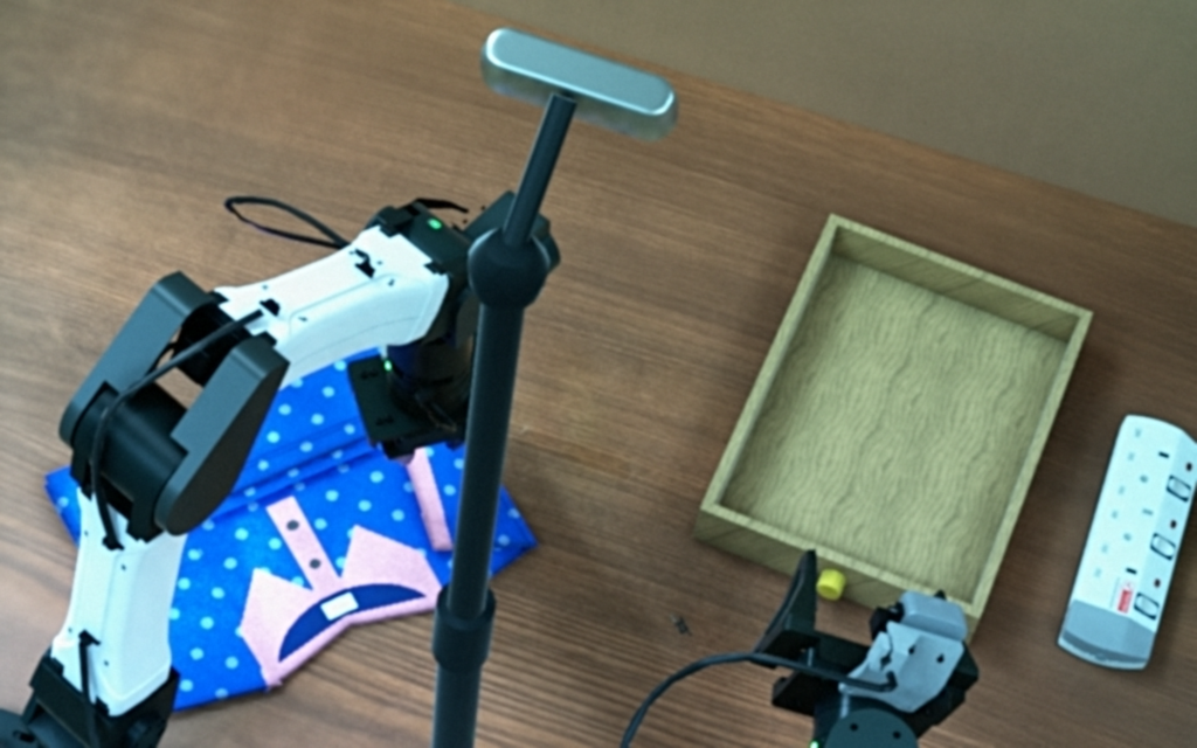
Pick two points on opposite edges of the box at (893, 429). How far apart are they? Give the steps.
Real span ≈ 21.6 cm
Edges: (757, 378), (1029, 481)
Apparent span = √((1029 − 757)² + (481 − 378)²) = 291 px
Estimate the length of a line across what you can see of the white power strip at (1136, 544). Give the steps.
Real span ≈ 6.7 cm
Edges: (1090, 532), (1175, 555)
Apparent span = √((1175 − 1090)² + (555 − 532)²) = 88 px
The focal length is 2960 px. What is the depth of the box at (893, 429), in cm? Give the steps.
Depth = focal length × real span ÷ apparent span = 2960 × 21.6 ÷ 291 = 219.7 cm
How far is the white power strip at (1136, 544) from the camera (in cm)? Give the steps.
Depth = focal length × real span ÷ apparent span = 2960 × 6.7 ÷ 88 = 225.4 cm
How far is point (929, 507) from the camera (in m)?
2.227
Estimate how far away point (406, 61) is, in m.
2.412
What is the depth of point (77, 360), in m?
2.229
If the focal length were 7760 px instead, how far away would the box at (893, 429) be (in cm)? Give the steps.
Depth = focal length × real span ÷ apparent span = 7760 × 21.6 ÷ 291 = 576.0 cm
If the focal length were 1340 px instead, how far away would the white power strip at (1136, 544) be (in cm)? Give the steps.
Depth = focal length × real span ÷ apparent span = 1340 × 6.7 ÷ 88 = 102.0 cm
